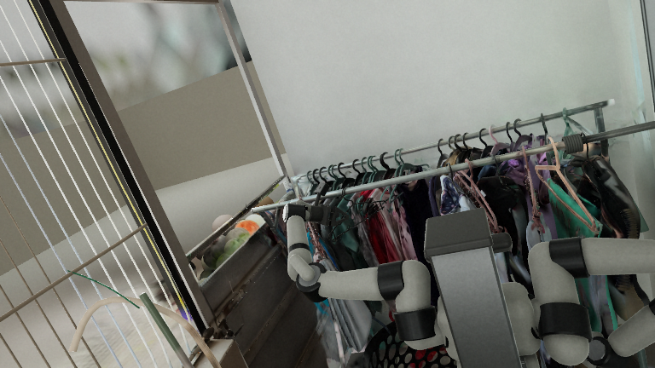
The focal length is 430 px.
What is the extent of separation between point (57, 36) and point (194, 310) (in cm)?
89.7

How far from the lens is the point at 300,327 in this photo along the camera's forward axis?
2.01 meters

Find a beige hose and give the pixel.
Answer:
[186, 324]

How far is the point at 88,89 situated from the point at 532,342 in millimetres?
1289

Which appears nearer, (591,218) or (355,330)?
(591,218)

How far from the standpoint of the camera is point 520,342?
0.89m

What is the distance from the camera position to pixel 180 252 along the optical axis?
139.6 cm

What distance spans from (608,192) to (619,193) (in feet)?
0.09

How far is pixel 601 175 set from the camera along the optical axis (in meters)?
1.17

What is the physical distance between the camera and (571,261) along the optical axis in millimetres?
894

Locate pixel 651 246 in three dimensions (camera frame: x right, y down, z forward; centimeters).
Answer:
(63.3, 12.3, 83.7)

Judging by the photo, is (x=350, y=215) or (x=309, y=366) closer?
(x=350, y=215)

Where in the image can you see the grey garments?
(349, 321)

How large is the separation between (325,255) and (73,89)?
91.1 cm

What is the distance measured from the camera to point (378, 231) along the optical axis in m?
1.81

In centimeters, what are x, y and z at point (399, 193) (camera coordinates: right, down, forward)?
(29.6, 4.0, 175.8)

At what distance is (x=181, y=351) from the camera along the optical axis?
1049mm

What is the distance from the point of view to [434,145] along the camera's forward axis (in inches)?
67.17

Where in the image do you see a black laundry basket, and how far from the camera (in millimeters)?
[377,341], 1618 millimeters

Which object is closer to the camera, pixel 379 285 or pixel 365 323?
pixel 379 285
